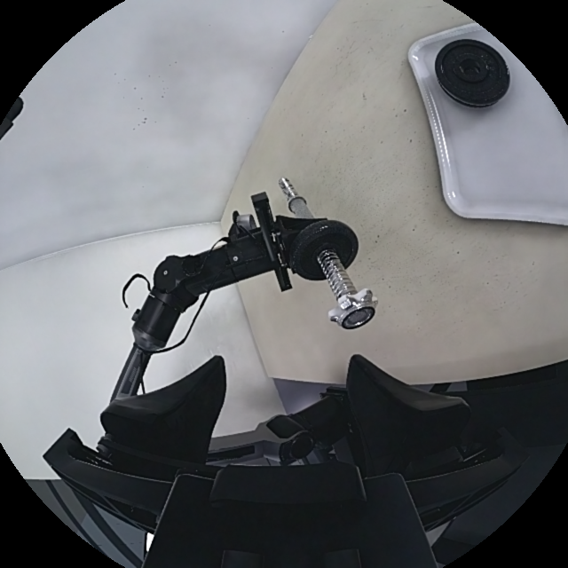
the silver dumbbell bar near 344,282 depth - 23.2 centimeters
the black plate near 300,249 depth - 26.2 centimeters
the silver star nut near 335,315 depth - 21.5 centimeters
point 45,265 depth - 54.2 centimeters
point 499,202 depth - 15.2 centimeters
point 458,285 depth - 22.4 centimeters
